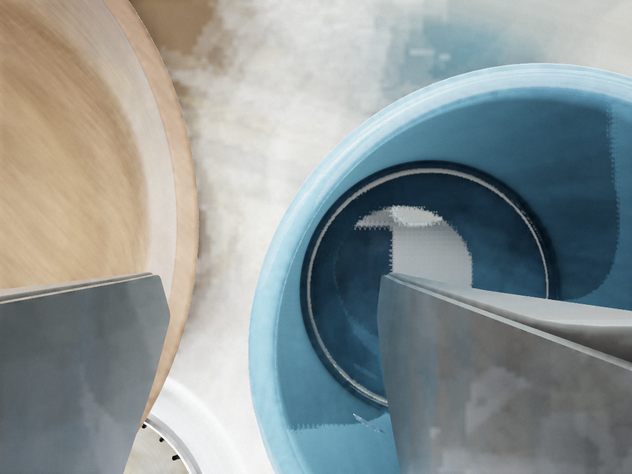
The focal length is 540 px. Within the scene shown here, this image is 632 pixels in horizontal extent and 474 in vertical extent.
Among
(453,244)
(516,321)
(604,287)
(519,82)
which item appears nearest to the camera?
(516,321)

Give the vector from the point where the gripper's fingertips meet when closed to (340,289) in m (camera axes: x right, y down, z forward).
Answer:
(0.016, 0.005, 0.063)

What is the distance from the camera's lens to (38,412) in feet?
0.186

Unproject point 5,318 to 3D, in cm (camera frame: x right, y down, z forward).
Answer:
(-2.9, 0.8, 5.0)

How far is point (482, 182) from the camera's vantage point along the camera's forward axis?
16.2cm

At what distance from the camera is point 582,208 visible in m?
0.132

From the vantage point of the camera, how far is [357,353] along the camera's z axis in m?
0.163

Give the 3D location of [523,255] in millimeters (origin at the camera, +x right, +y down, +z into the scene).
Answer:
(62, 6, 163)

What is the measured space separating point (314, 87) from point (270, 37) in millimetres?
20

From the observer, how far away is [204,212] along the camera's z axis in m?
0.174

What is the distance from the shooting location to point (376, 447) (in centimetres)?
13.0

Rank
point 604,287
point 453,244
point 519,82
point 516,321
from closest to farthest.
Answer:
point 516,321
point 519,82
point 604,287
point 453,244

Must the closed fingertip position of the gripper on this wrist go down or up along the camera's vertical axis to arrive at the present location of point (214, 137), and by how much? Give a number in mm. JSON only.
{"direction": "up", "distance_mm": 42}

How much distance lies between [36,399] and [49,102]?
0.444ft

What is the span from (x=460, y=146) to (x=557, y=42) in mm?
43

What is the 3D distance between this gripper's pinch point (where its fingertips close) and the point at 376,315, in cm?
6.9

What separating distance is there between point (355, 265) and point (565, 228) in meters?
0.059

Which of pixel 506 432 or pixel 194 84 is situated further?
pixel 194 84

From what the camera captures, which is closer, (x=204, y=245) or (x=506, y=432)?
(x=506, y=432)

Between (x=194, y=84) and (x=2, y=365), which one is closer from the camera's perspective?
(x=2, y=365)

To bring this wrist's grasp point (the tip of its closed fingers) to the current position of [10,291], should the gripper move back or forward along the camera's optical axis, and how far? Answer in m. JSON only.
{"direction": "back", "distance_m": 0.042}

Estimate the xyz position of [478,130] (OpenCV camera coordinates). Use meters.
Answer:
(0.034, -0.022, 0.113)

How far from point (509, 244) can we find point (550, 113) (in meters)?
0.075

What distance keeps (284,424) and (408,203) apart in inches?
3.71

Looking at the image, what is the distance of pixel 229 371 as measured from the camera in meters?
0.175

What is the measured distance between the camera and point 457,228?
16.2cm

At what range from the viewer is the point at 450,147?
0.135 m
